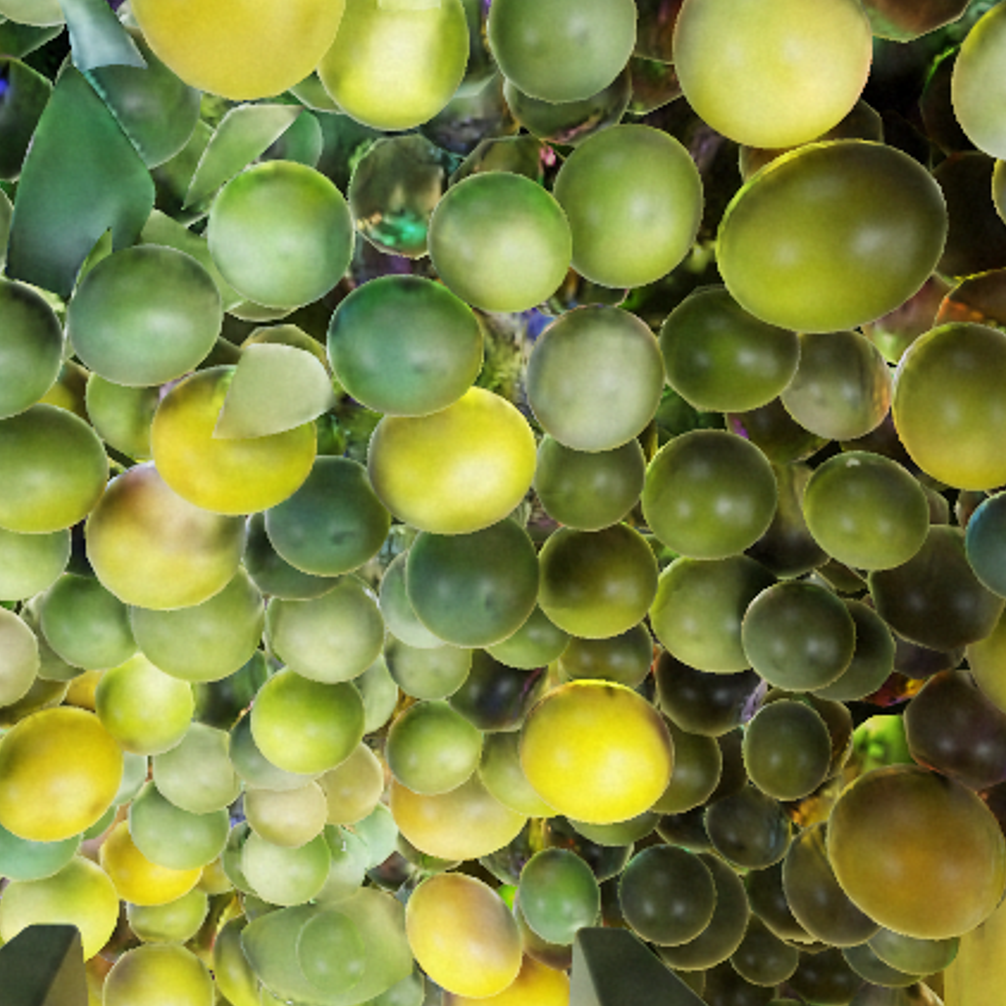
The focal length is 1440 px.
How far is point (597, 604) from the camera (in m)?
0.23
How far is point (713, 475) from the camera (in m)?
0.22
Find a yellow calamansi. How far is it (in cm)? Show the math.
Location: (32, 778)
Edge pixels: (16, 724), (90, 826)
Size in the image = sqrt((90 - 16)^2 + (826 - 724)^2) = 126 px
True size ≈ 2.3 cm
Distance from the camera = focal length * true size / size in the image = 1440 * 2.3 / 126 = 26.3 cm
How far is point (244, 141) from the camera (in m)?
0.19
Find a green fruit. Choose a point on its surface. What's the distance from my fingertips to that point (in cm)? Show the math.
Where the fingertips would meet: at (327, 956), depth ≈ 11.4 cm
Green fruit: at (137, 318), depth ≈ 18.9 cm
Forward = object depth - fingertip depth = 18.9 - 11.4 = 7.5 cm
Right of the fingertips ≈ -2.7 cm
Down from the fingertips ≈ -5.6 cm
Total distance = sqrt(forward^2 + right^2 + down^2) = sqrt(7.5^2 + (-2.7)^2 + (-5.6)^2) = 9.7 cm
